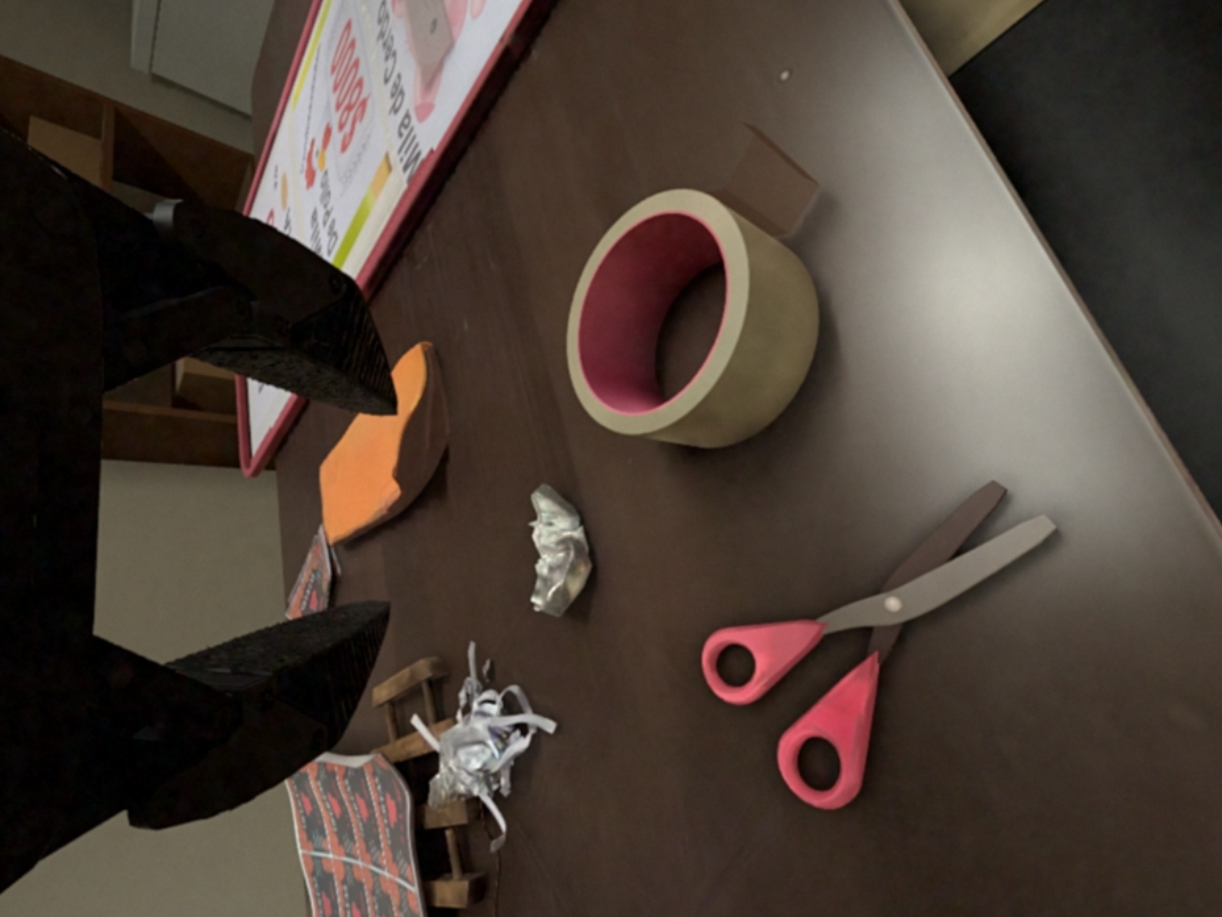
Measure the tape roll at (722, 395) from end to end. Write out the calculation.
True span: about 11.6 cm
Opposite edges: (595, 420), (802, 213)
Span in the image = sqrt((802 - 595)^2 + (420 - 213)^2) = 293 px
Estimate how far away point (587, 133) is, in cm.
32.7
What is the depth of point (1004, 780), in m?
0.171
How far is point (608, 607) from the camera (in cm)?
29.8
